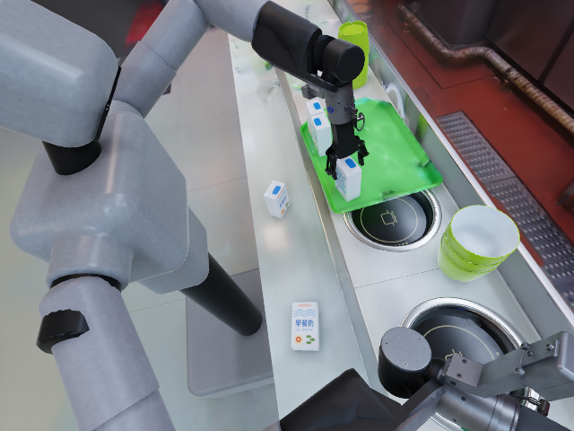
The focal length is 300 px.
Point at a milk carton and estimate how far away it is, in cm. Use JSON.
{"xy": [278, 189], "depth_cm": 85.4}
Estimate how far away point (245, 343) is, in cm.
124.8
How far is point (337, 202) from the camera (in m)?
0.780
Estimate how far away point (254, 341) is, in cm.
124.6
